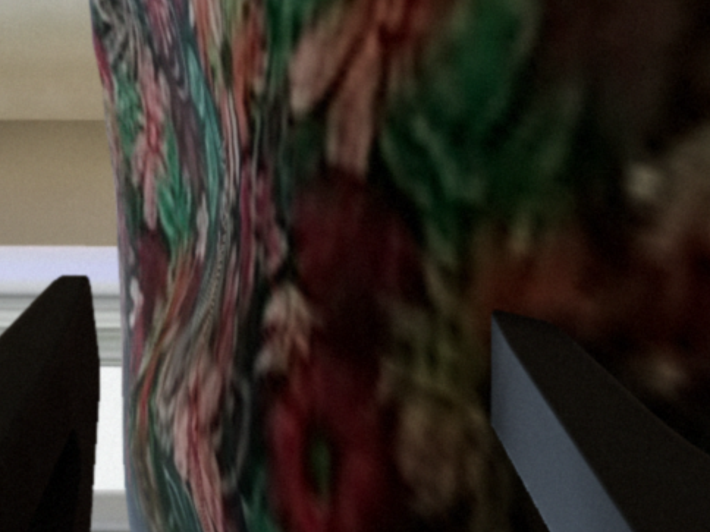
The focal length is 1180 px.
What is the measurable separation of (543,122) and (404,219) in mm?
16

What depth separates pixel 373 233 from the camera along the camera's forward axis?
112mm

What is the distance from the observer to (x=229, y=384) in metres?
0.134

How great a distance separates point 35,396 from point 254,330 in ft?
0.147

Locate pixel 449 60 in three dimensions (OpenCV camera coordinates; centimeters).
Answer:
(0.8, -1.8, 10.6)

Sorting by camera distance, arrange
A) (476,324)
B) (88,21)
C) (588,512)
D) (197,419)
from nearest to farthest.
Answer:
(588,512) < (476,324) < (197,419) < (88,21)

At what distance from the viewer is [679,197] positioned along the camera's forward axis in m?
0.096

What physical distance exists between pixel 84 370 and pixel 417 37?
0.142 feet

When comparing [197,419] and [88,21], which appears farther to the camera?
[88,21]

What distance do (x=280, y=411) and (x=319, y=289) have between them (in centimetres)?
1.5

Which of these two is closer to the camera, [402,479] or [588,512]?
[588,512]

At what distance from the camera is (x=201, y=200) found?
0.195 meters

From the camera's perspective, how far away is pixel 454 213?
105 millimetres

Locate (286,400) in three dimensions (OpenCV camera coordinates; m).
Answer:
(-0.007, 0.014, 0.121)

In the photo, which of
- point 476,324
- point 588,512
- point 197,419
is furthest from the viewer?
point 197,419

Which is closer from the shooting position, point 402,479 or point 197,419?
point 402,479

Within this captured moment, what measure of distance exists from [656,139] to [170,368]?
0.334ft

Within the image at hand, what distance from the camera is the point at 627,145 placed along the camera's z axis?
9.8 cm

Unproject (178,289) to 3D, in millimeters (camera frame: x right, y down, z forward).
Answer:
(-31, 4, 205)

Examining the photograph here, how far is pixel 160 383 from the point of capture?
0.186 meters

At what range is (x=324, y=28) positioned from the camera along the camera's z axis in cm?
12.0

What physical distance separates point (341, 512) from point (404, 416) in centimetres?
1.2

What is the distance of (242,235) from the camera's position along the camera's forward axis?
5.38 inches
